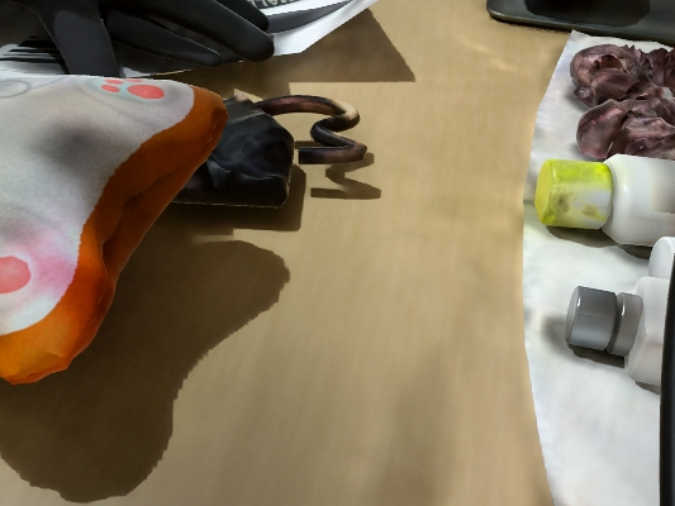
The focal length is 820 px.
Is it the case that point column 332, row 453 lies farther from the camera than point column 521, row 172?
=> no
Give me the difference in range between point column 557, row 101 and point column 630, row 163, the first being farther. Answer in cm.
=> 7.5 centimetres
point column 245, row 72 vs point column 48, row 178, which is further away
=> point column 245, row 72
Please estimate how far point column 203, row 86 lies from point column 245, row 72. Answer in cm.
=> 2.2 centimetres
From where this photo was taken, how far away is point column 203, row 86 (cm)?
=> 34.7 centimetres
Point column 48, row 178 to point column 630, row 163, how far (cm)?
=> 18.6 centimetres
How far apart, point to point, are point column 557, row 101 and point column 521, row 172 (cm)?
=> 5.7 centimetres
